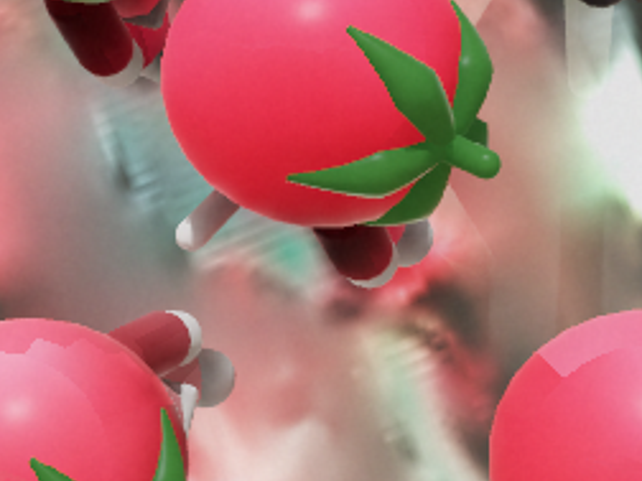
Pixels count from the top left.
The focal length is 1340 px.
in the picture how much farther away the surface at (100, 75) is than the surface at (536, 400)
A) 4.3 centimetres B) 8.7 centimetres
A) 4.3 centimetres
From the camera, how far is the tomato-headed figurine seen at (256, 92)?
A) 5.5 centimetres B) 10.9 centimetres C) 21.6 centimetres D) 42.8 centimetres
B) 10.9 centimetres
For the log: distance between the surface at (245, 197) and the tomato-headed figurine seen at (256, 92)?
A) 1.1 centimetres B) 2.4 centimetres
A) 1.1 centimetres
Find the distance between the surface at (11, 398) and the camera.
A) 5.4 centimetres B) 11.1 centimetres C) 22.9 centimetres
B) 11.1 centimetres
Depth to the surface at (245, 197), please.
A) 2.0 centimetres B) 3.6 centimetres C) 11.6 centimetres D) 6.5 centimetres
C) 11.6 centimetres
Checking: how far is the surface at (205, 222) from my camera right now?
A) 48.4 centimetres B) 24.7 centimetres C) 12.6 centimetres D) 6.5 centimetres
C) 12.6 centimetres
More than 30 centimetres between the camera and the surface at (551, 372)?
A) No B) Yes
A) No
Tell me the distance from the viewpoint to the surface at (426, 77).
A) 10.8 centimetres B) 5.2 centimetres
A) 10.8 centimetres
